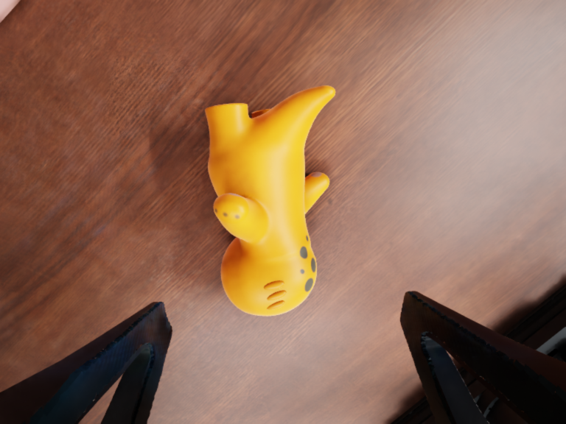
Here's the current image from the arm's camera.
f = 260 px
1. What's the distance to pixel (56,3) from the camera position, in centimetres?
16.6 cm.
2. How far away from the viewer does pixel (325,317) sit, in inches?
9.2 in.
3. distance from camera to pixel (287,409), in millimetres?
254 mm.
